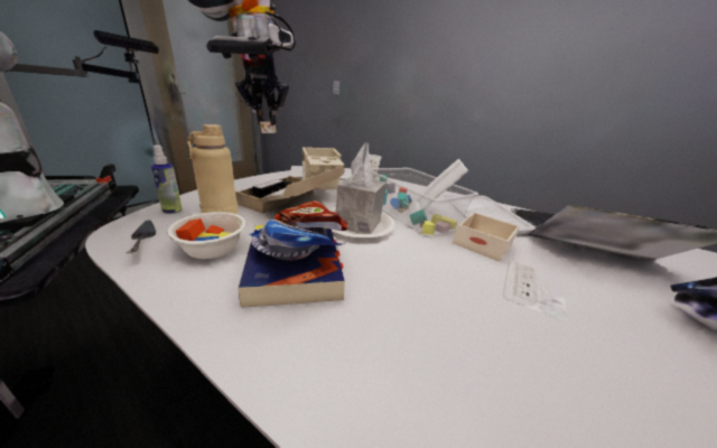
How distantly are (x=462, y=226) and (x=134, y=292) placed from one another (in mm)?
745

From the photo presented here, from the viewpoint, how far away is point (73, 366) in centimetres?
111.0

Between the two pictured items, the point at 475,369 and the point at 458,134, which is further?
the point at 458,134

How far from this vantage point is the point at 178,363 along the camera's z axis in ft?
3.82

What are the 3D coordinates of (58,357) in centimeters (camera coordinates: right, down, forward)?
(-129.9, 58.0, 113.8)

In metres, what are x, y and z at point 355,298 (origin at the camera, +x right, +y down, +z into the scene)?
(-0.005, 0.146, 0.515)

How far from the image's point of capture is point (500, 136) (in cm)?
198.4

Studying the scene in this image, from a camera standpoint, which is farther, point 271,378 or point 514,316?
point 514,316

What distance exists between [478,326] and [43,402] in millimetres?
1562

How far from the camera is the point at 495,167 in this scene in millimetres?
2068

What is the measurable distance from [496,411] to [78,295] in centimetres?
207.5

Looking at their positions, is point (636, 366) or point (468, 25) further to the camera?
point (468, 25)

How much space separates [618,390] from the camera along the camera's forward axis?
38.9 cm

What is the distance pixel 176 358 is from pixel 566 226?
1.59 m

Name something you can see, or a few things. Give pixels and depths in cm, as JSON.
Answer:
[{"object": "blue snack bag", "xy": [285, 235], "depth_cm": 42.7}, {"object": "white bowl", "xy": [232, 226], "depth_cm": 66.4}, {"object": "tan water bottle", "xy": [213, 175], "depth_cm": 66.4}, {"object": "dark blue book", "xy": [262, 282], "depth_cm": 46.4}, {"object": "light wooden tray", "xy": [494, 241], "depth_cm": 68.2}]

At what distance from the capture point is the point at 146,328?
1.31 metres

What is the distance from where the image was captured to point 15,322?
127.7cm

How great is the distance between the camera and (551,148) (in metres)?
1.85
